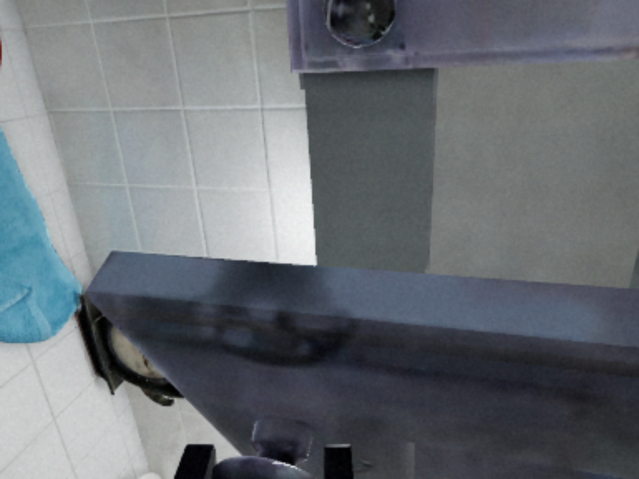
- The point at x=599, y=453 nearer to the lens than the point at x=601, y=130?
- yes
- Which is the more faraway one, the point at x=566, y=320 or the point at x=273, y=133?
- the point at x=273, y=133
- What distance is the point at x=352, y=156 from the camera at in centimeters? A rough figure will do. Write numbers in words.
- twenty-five centimetres
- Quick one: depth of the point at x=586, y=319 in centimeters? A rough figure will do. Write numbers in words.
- eight centimetres
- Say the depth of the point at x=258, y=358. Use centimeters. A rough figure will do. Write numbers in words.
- ten centimetres
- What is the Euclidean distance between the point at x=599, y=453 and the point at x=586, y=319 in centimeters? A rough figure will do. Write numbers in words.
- four centimetres
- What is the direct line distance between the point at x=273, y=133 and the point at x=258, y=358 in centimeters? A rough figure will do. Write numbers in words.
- fifty centimetres
